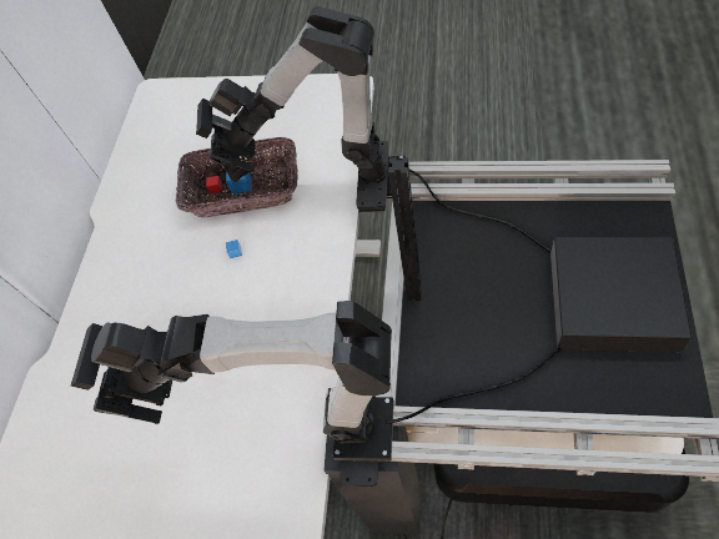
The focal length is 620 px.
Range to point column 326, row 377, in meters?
1.31
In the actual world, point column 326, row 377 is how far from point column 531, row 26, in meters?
2.25
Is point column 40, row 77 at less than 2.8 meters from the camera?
yes
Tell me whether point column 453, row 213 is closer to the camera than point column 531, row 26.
yes
